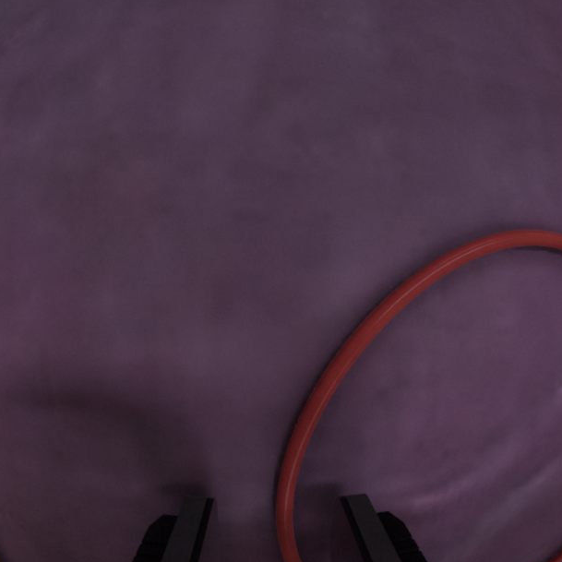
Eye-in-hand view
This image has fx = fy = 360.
The camera's distance to the spot at pixel <16, 450> comes out to 7.9 cm.
The camera's distance to the spot at pixel <376, 160> comes out to 8.3 cm.
The camera's distance to the spot at pixel <149, 252> comes out to 8.1 cm.
The camera's distance to the spot at pixel <198, 273> comes out to 8.1 cm.
The camera's distance to the spot at pixel <243, 132> comes out to 8.1 cm.
The camera's distance to the spot at pixel <171, 377> comes out to 8.1 cm.
The spot at pixel <266, 191> is at a depth of 8.2 cm.
The spot at pixel <149, 252> and the spot at pixel <266, 191> sit about 3.0 cm from each other.
